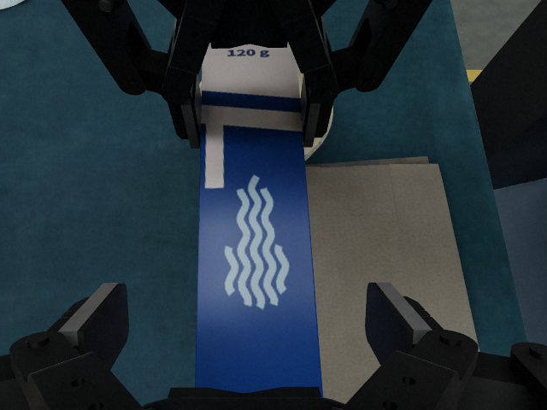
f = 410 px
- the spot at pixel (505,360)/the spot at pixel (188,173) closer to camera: The spot at pixel (505,360).
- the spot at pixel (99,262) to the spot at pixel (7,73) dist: 229 mm.
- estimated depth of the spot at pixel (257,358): 176 mm.
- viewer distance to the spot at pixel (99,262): 349 mm.
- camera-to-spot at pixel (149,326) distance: 334 mm.
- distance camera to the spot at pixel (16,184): 368 mm.
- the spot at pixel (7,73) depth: 407 mm.
